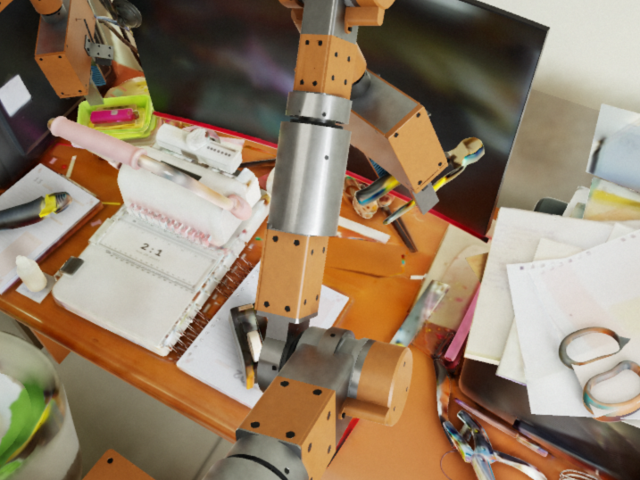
When you look at this picture and think about how far things are from the camera, which would you say is nearer, the point at (x=167, y=281) or the scissors at (x=586, y=397)?
scissors at (x=586, y=397)

Answer this for the image: the loose paper sheet at (x=609, y=288) closer to the camera than the long ruler at (x=422, y=314)? Write 1 for yes and 0 for no.
1

How far does the camera sit from the white ring bound planner at (x=213, y=342), in inches?
41.4

Please estimate how far the scissors at (x=586, y=397) lies from the long ruler at (x=422, y=314). Give it in inches.
14.4

At what distance from the camera does the point at (x=470, y=110) appear, in inches?
35.4

Could you estimate how far the point at (x=386, y=413) is from the camera, in inches?
21.4

